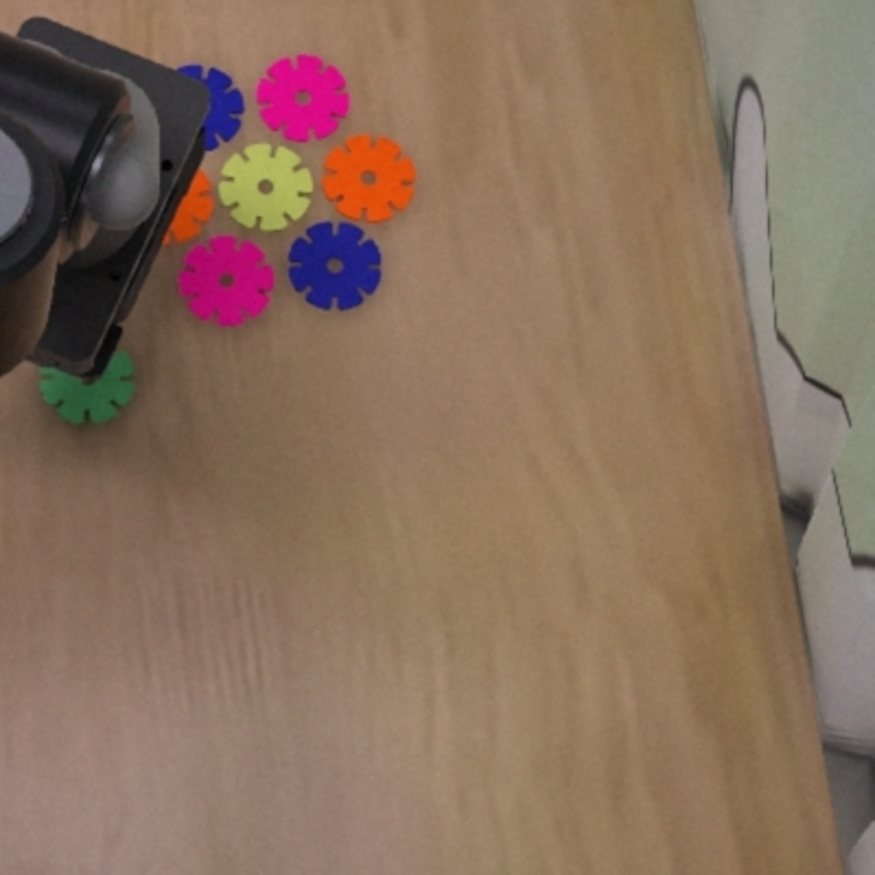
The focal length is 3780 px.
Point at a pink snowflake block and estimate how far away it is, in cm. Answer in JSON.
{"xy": [307, 121], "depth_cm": 133.9}
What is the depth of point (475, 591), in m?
1.29
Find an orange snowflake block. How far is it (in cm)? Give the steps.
Pixel: (377, 211)
Endpoints: (322, 179), (415, 179)
Size in the image = 415 - 322 = 93 px
Actual size ≈ 3.3 cm
Depth = focal length · actual size / size in the image = 3780 · 3.3 / 93 = 134.1 cm
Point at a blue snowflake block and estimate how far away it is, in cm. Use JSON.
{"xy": [355, 272], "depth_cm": 132.2}
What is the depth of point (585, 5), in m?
1.36
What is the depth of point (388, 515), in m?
1.30
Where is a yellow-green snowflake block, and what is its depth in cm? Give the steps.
Pixel: (302, 180)
Endpoints: (218, 188), (312, 188)
Size in the image = 312 - 218 = 94 px
Actual size ≈ 3.3 cm
Depth = focal length · actual size / size in the image = 3780 · 3.3 / 94 = 132.7 cm
